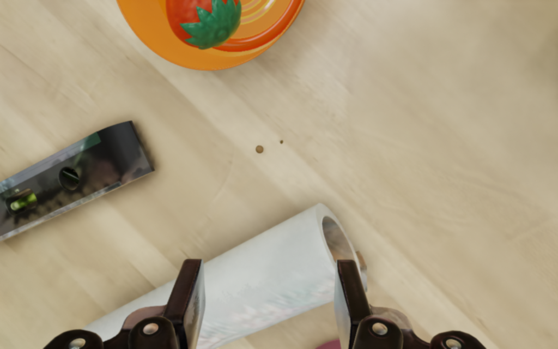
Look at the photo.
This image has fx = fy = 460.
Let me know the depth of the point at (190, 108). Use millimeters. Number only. 319
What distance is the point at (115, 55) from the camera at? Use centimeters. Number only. 33
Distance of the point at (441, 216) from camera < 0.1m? nope
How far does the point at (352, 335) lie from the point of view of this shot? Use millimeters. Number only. 137
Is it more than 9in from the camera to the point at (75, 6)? yep
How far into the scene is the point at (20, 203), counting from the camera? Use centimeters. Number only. 36
